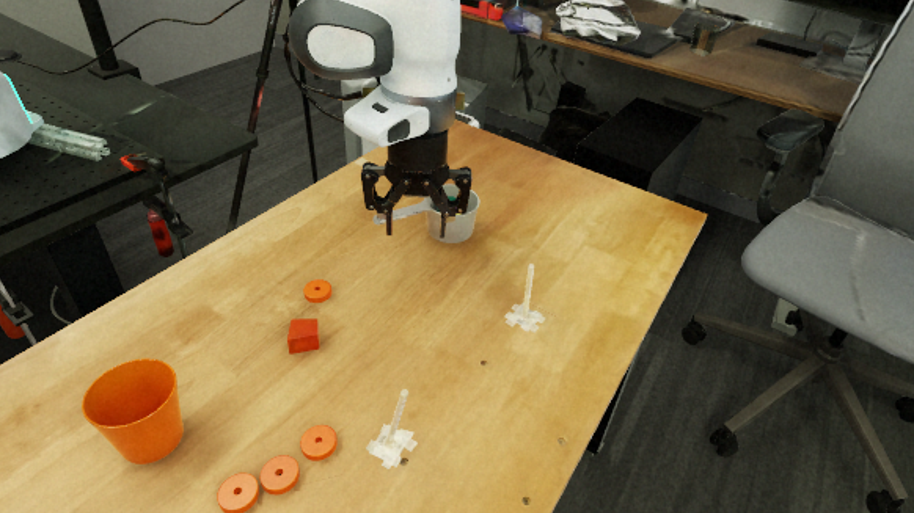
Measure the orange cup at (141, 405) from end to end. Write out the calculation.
Real size ~ 10.1 cm
Edges: (107, 371), (178, 443)
Size in pixels = sqrt((178 - 107)**2 + (443 - 371)**2) = 101 px
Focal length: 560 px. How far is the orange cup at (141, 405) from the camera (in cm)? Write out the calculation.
Depth = focal length * real size / size in pixels = 560 * 10.1 / 101 = 56.0 cm
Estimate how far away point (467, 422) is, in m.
0.635
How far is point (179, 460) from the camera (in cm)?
57.0
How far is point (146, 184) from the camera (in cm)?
84.2
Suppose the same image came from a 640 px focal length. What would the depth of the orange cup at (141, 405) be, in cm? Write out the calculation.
Depth = focal length * real size / size in pixels = 640 * 10.1 / 101 = 64.0 cm
